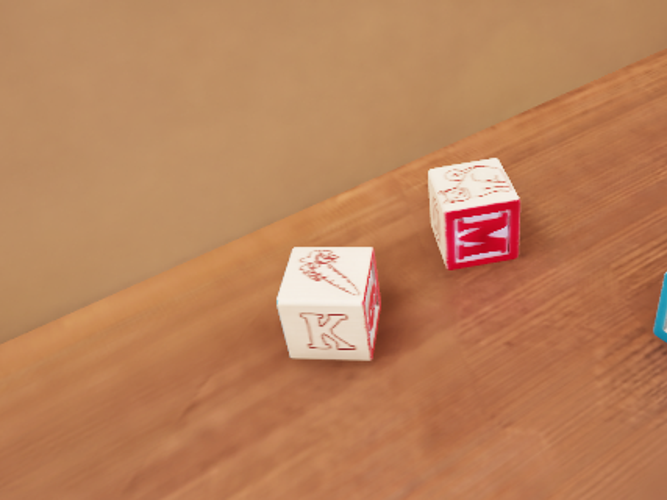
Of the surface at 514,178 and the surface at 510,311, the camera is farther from the surface at 514,178.
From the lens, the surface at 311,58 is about 300 millimeters away.
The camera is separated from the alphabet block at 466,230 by 280 millimeters.
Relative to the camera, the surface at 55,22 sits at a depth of 245 millimeters.
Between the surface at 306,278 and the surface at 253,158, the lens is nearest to the surface at 306,278.
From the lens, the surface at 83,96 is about 262 millimeters away.
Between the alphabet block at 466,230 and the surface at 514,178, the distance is 67 millimeters.
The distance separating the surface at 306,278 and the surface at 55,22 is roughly 120 millimeters.
